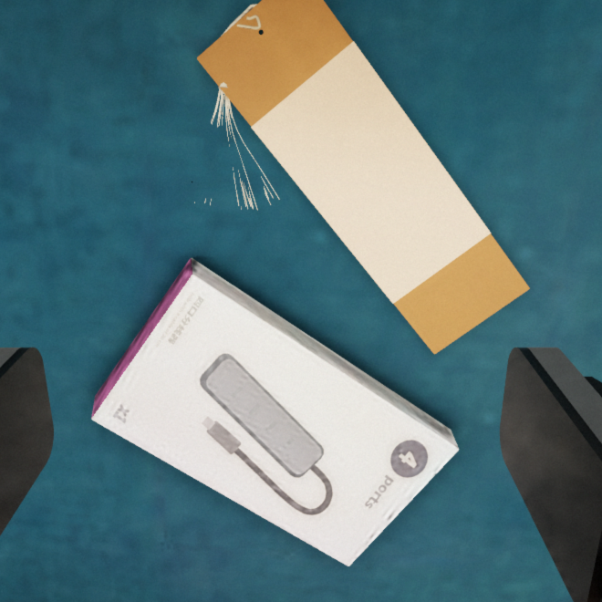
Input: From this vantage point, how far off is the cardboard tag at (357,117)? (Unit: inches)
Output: 12.9 inches
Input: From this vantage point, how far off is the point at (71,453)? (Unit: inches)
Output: 15.9 inches
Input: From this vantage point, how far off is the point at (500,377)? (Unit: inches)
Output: 15.2 inches
